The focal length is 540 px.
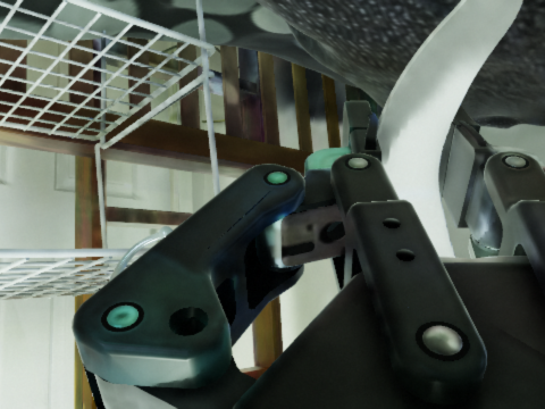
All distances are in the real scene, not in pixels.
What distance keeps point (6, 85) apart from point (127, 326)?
2.578 feet

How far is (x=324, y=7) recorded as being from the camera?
1.599 ft

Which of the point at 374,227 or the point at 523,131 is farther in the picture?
the point at 523,131

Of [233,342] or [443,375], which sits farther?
[233,342]

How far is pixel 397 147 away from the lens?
0.148 m

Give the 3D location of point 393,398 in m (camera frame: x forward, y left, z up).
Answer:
(0.071, -0.016, -0.026)

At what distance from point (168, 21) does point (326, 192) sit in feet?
2.245

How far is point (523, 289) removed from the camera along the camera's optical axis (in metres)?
0.089

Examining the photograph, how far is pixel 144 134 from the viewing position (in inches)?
34.97

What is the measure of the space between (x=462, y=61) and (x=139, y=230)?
1.694 meters

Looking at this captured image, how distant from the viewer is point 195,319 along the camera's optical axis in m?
0.085

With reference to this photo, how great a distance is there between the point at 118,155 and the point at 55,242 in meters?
0.822

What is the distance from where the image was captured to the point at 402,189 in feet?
0.510

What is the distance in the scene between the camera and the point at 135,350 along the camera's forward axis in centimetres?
7.8

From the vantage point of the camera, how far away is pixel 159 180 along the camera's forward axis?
1840 mm

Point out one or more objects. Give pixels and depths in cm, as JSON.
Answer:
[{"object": "white wire shelf rack", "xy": [203, 42], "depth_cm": 48.8}]

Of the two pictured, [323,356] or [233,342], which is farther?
[233,342]

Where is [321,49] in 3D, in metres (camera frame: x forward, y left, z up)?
(0.623, -0.057, 0.178)
